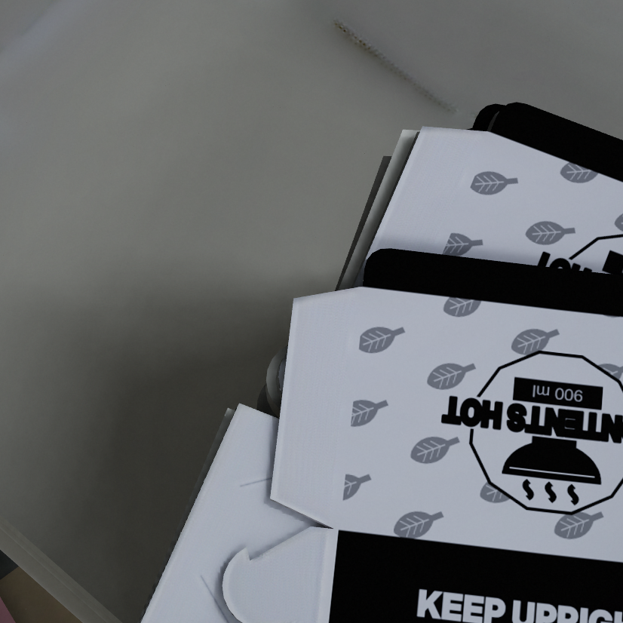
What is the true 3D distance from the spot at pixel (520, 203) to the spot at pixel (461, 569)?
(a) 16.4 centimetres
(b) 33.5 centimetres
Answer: (a) 16.4 centimetres
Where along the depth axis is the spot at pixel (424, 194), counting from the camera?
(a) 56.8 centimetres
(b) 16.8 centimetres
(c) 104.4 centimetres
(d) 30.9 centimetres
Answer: (c) 104.4 centimetres
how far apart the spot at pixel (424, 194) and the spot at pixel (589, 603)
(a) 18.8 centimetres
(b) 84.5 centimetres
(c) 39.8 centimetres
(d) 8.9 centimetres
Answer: (a) 18.8 centimetres
